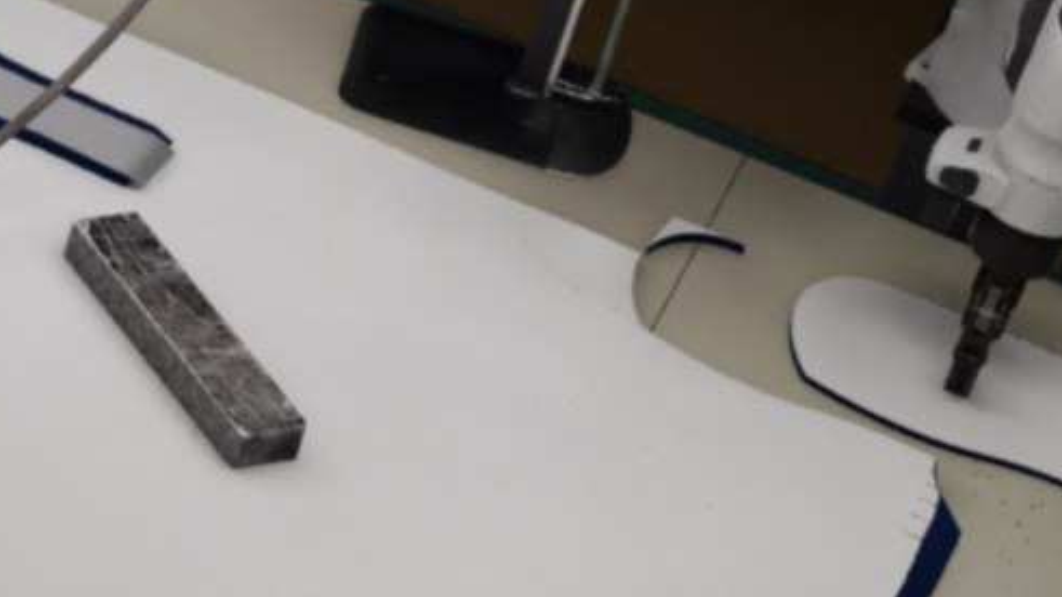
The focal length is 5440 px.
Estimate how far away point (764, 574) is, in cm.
406.4
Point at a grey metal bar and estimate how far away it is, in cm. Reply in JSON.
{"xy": [171, 319], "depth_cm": 404.8}
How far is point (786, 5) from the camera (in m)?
6.074
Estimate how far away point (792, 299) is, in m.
4.402
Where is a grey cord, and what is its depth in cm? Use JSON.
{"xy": [42, 102], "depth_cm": 411.2}
